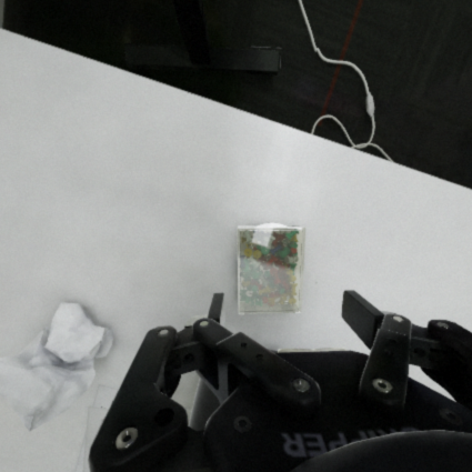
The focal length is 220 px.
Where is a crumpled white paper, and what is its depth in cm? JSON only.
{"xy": [51, 387], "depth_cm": 19.5}
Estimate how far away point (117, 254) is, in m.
0.239
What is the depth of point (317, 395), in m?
0.065
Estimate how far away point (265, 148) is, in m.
0.221
